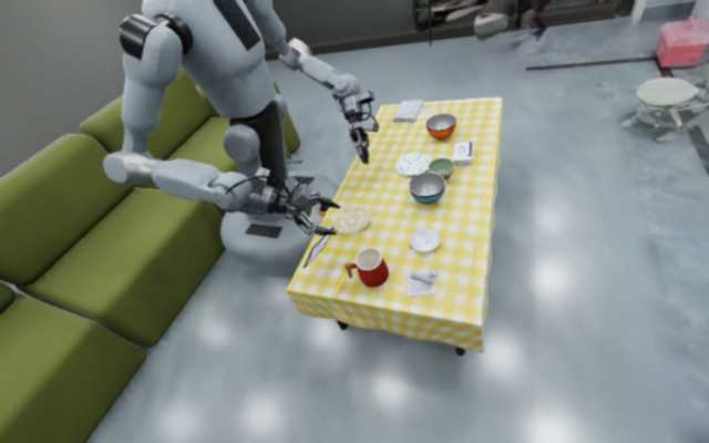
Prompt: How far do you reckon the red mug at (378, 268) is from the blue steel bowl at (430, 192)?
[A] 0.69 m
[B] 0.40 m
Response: B

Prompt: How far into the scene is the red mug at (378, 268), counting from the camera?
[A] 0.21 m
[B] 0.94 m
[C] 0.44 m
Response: B

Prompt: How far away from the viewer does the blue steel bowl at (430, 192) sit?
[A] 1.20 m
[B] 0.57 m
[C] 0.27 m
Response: A

